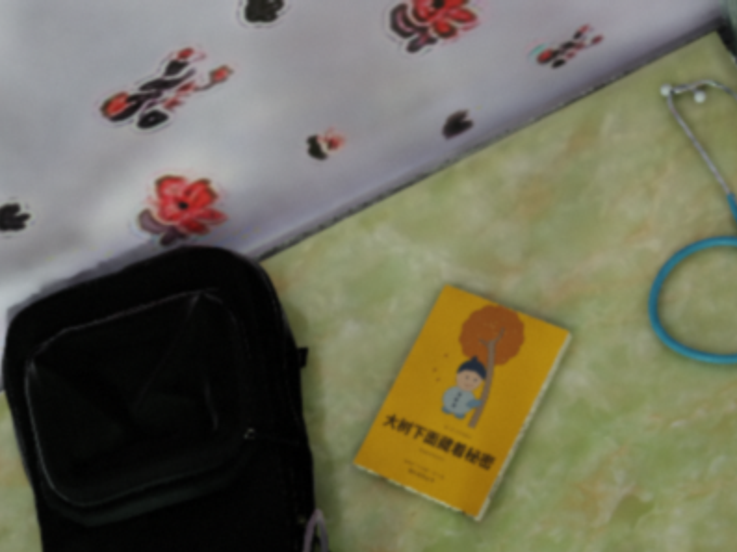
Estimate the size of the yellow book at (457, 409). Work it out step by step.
Actual size ≈ 20.7 cm
Edges: (416, 494), (507, 308)
Size in the image = sqrt((507 - 416)^2 + (494 - 308)^2) = 207 px
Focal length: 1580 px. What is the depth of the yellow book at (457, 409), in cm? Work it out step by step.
Depth = focal length * actual size / size in the image = 1580 * 20.7 / 207 = 158.0 cm
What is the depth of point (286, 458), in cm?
152.6
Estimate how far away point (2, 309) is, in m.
1.639
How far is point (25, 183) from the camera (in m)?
1.477
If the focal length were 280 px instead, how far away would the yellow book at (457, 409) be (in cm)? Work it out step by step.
Depth = focal length * actual size / size in the image = 280 * 20.7 / 207 = 28.0 cm
